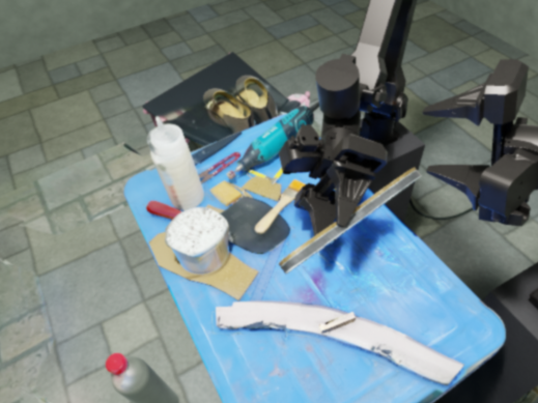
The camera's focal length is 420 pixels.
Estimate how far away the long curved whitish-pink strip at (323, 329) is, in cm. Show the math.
Actual span ≈ 34.8 cm
Opposite edges: (232, 306), (464, 365)
Span in pixels = √((464 - 232)² + (365 - 306)²) = 239 px
Distance = focal length × actual span / span in pixels = 420 × 34.8 / 239 = 61.2 cm
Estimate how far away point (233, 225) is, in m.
0.760
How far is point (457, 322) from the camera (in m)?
0.635
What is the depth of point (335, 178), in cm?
53.9
